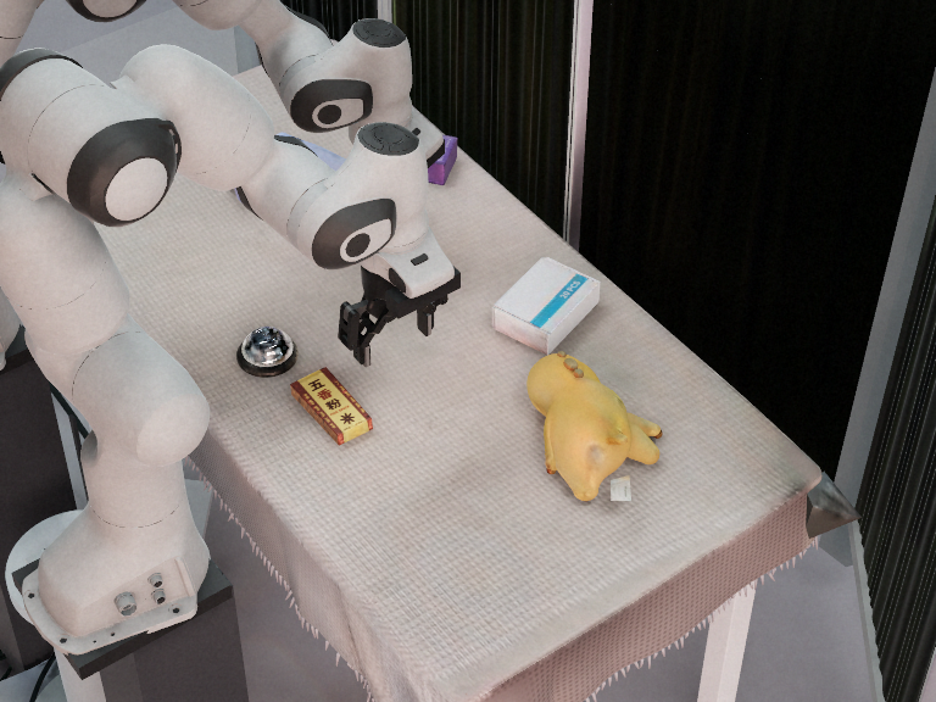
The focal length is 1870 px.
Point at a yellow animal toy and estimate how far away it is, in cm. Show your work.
Location: (569, 389)
Opposite edges: (547, 470), (613, 391)
Size in the image = √((613 - 547)² + (470 - 391)²) = 103 px
True size ≈ 13.1 cm
Distance = focal length · true size / size in the image = 1870 · 13.1 / 103 = 237.8 cm
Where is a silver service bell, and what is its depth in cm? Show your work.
Location: (269, 345)
Opposite edges: (248, 372), (287, 334)
Size in the image = √((287 - 248)² + (372 - 334)²) = 54 px
True size ≈ 7.4 cm
Distance = focal length · true size / size in the image = 1870 · 7.4 / 54 = 256.3 cm
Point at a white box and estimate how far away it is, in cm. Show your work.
Location: (518, 315)
Opposite edges: (519, 279), (572, 329)
Size in the image = √((572 - 519)² + (329 - 279)²) = 73 px
True size ≈ 10.1 cm
Distance = focal length · true size / size in the image = 1870 · 10.1 / 73 = 258.7 cm
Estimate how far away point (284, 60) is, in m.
2.47
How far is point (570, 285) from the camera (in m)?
2.56
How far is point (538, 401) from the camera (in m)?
2.41
